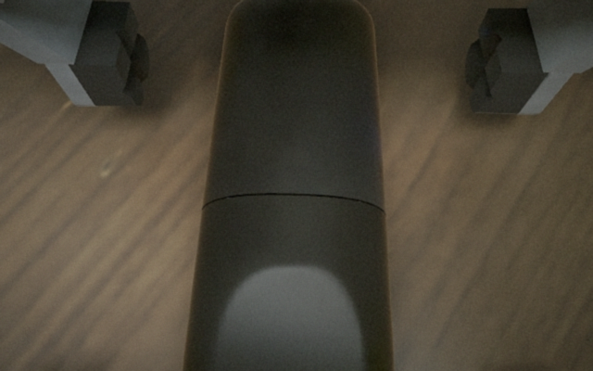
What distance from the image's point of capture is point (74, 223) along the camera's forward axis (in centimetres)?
11.6

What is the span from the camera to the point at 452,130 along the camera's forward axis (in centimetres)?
12.7

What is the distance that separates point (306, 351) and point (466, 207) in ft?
0.189

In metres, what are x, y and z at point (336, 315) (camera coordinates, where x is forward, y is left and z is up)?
(0.088, -0.007, -0.024)

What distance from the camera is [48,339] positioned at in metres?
0.104

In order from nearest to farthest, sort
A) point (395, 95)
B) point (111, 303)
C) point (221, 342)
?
point (221, 342) → point (111, 303) → point (395, 95)

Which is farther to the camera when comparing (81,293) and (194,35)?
(194,35)

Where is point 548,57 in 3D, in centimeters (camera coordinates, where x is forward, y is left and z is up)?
(9.5, -5.1, 2.6)

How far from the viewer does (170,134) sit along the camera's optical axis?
0.127 metres

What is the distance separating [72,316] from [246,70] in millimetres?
69

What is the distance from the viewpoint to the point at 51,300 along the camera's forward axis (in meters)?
0.108

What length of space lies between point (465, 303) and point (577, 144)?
55 mm

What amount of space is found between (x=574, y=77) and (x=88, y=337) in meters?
0.144

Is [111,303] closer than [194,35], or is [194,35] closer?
[111,303]

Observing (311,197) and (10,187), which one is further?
(10,187)

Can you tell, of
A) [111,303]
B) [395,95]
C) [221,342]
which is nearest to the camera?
[221,342]

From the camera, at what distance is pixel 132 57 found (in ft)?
0.356

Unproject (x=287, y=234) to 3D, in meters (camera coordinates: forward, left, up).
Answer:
(0.092, 0.002, -0.010)

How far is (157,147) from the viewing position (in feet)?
0.410

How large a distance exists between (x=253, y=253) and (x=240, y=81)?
4.3 cm

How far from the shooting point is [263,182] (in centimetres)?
9.7

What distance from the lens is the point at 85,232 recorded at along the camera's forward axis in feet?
0.377

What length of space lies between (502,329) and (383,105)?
0.064 metres
